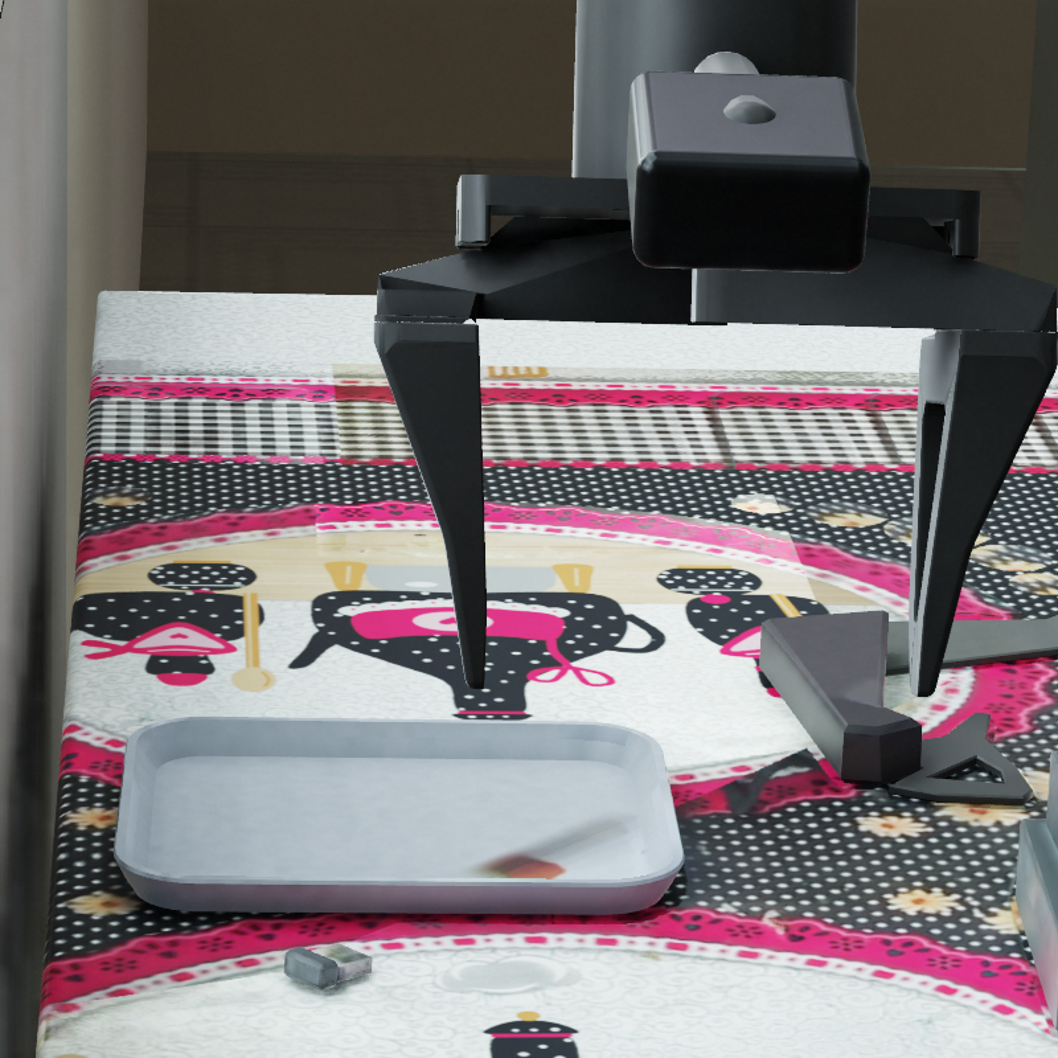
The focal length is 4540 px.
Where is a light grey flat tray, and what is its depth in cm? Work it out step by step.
Location: (180, 784)
Edges: (117, 813), (677, 817)
Apparent span = sqrt((677 - 117)^2 + (817 - 813)^2) = 560 px
True span: about 15.0 cm
Distance from the camera = focal length * true span / apparent span = 4540 * 15.0 / 560 = 121.6 cm
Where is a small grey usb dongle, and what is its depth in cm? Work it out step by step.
Location: (333, 960)
Edges: (284, 970), (371, 964)
Apparent span = sqrt((371 - 284)^2 + (970 - 964)^2) = 87 px
True span: about 2.2 cm
Distance from the camera = focal length * true span / apparent span = 4540 * 2.2 / 87 = 114.8 cm
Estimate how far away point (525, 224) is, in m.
0.945
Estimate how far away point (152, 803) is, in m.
1.245
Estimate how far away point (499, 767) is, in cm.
128.7
